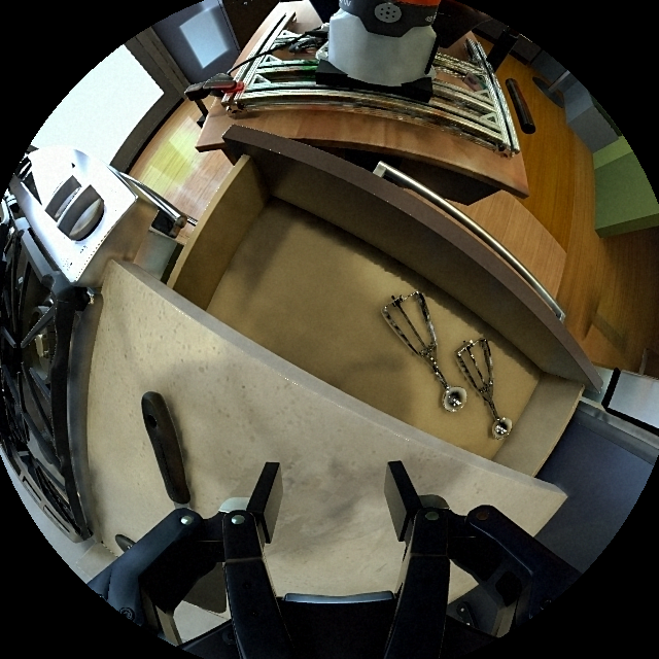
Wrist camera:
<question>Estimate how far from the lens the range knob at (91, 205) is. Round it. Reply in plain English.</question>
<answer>Looks like 0.13 m.</answer>
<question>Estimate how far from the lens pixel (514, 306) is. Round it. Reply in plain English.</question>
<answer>Looks like 0.23 m.</answer>
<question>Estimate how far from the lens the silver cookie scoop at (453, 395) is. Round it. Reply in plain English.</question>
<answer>Looks like 0.35 m.</answer>
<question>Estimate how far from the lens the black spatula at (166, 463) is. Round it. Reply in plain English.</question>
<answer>Looks like 0.16 m.</answer>
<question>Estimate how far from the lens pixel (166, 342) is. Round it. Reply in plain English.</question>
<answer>Looks like 0.17 m.</answer>
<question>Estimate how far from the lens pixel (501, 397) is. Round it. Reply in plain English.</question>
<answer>Looks like 0.35 m.</answer>
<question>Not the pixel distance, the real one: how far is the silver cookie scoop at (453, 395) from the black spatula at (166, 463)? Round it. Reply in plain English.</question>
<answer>Somewhere around 0.40 m.</answer>
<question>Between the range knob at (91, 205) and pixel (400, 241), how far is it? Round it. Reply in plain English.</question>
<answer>About 0.35 m.</answer>
